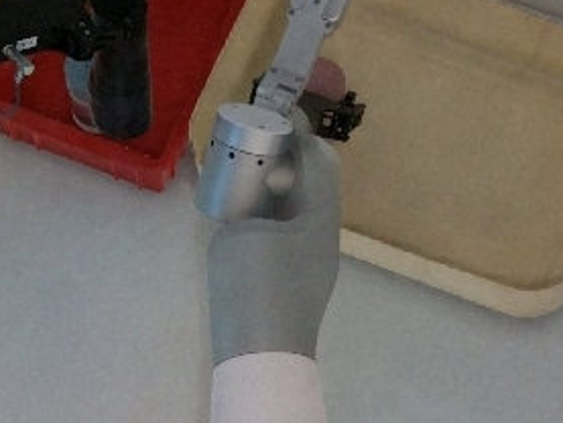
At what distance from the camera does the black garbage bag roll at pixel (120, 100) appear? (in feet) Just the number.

6.9

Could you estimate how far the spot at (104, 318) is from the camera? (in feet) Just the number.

7.3

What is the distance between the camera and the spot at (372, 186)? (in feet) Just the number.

7.4

